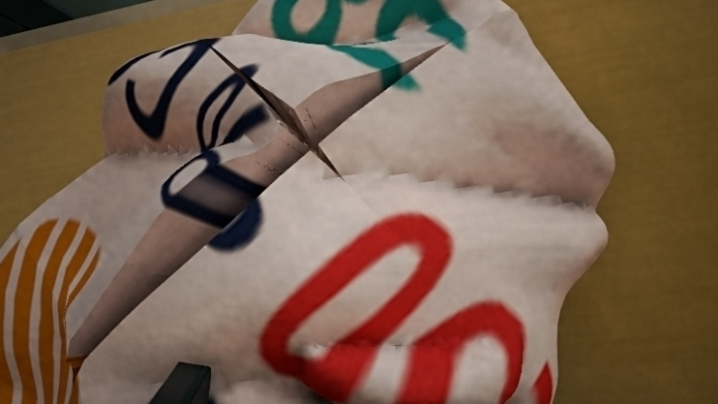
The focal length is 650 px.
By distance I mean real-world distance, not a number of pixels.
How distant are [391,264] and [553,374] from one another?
0.127 feet

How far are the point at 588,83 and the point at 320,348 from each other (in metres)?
0.15

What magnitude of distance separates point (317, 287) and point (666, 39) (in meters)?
0.16

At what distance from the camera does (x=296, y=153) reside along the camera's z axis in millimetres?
140

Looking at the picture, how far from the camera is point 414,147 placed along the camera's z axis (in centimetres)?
13.5

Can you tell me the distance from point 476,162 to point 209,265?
61 mm

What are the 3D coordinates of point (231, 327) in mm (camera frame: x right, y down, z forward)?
(-23, 22, 115)

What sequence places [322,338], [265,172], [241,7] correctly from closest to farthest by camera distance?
[322,338] → [265,172] → [241,7]

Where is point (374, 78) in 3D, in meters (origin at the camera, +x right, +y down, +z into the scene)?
(0.003, -0.027, 0.141)

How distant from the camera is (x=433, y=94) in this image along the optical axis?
5.54 inches

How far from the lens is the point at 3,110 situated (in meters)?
0.28

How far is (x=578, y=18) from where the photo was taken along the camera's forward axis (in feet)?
0.72

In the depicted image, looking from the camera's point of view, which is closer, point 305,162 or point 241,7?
point 305,162

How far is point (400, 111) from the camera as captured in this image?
136mm

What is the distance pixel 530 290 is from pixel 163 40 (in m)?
0.20

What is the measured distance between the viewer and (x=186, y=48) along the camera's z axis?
0.506ft

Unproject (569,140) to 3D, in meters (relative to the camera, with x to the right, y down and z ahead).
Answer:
(0.046, -0.013, 0.143)

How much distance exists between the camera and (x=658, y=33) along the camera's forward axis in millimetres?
212

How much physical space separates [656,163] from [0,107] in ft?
0.88

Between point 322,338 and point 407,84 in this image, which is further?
point 407,84

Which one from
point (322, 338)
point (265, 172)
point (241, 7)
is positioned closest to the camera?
point (322, 338)

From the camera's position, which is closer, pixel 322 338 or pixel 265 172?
pixel 322 338

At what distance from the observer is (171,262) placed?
0.14m
